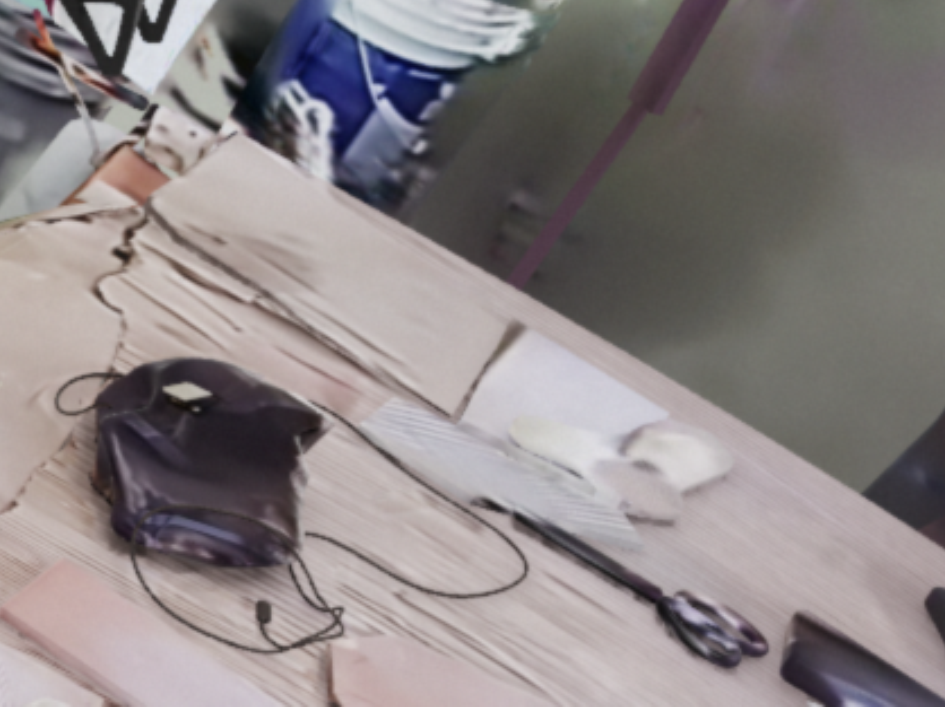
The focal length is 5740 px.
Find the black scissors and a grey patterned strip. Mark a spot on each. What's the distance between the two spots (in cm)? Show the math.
Black scissors: pixel (706, 624), depth ≈ 474.7 cm
Grey patterned strip: pixel (457, 452), depth ≈ 479.4 cm
Offset across the image ≈ 25.0 cm
Depth offset = 479.4 - 474.7 = 4.7 cm
Straight-line distance = sqrt(offset across the image^2 + depth offset^2) = sqrt(25.0^2 + 4.7^2) = 25.4 cm
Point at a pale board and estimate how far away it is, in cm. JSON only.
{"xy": [523, 378], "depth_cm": 495.9}
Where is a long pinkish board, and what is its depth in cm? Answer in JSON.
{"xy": [127, 633], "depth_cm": 431.2}
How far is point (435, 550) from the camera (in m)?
4.65
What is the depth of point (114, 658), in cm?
427.5
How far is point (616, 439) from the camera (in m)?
4.91
